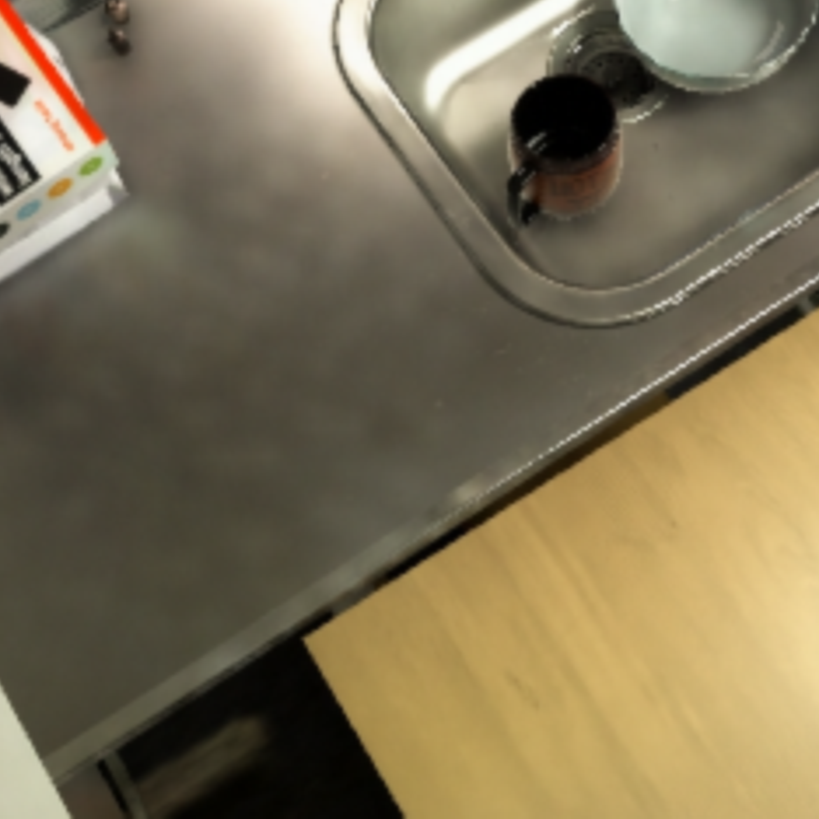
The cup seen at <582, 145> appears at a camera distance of 4ft.
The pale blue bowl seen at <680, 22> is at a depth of 4ft.
